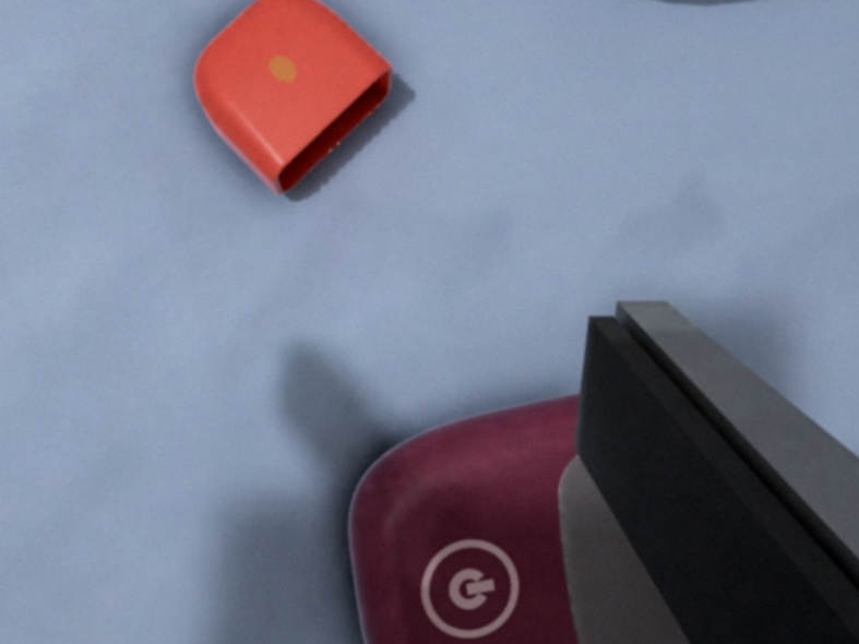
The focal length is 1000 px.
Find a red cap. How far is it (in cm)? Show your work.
Pixel: (270, 119)
Opposite edges: (224, 141), (346, 22)
Size in pixels = √((346 − 224)² + (141 − 22)²) = 170 px
Real size ≈ 2.8 cm
Depth = focal length × real size ÷ size in pixels = 1000 × 2.8 ÷ 170 = 16.5 cm
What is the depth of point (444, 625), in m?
0.170
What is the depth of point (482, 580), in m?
0.170
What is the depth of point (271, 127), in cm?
16.3
